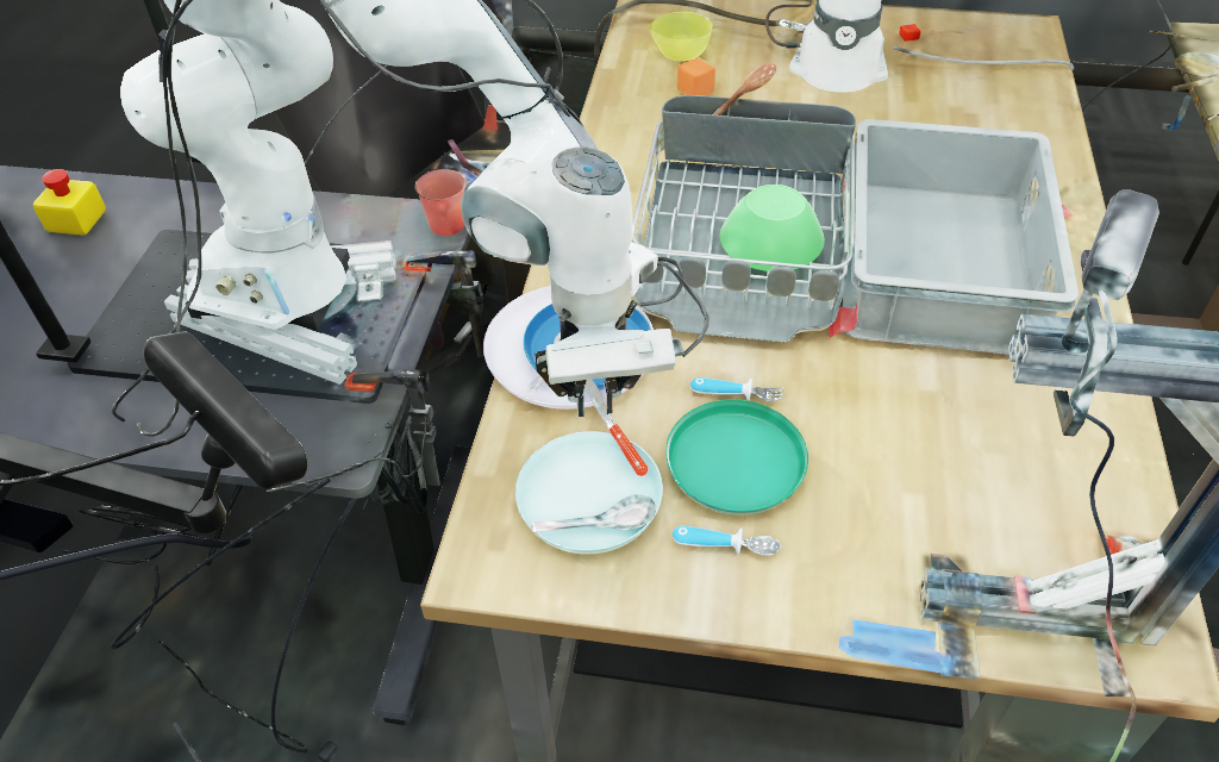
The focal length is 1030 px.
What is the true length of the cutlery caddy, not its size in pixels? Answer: 0.30 m.
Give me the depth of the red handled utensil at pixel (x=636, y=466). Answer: 1.31 m.
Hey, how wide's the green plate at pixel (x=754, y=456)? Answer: 0.18 m.
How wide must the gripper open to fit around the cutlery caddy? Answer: 0.10 m.
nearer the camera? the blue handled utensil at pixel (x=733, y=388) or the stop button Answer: The blue handled utensil.
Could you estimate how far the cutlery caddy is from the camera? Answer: 1.63 m.
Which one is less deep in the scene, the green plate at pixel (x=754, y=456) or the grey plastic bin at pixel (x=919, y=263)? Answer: The green plate.
